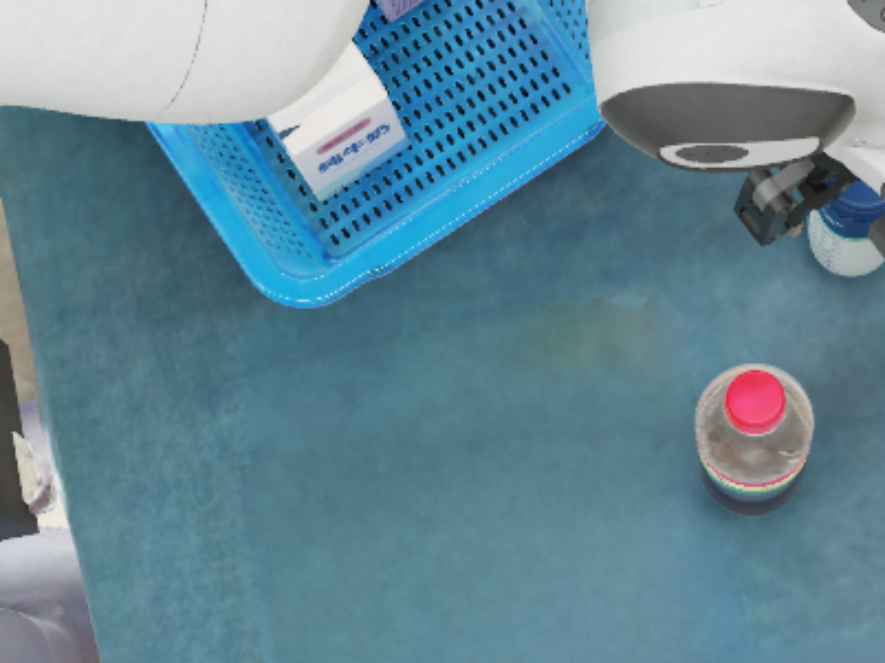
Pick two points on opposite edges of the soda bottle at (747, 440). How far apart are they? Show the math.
Real size ≈ 6.0 cm
Endpoints: (695, 440), (809, 440)
Size in the image = 809 − 695 = 114 px
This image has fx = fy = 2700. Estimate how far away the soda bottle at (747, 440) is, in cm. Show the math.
Depth = focal length × real size / size in the image = 2700 × 6.0 / 114 = 142.1 cm
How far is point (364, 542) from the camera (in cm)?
158.8
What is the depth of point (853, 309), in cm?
160.1
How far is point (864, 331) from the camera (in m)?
1.600
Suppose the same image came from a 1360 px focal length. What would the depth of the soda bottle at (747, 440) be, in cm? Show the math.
Depth = focal length × real size / size in the image = 1360 × 6.0 / 114 = 71.6 cm
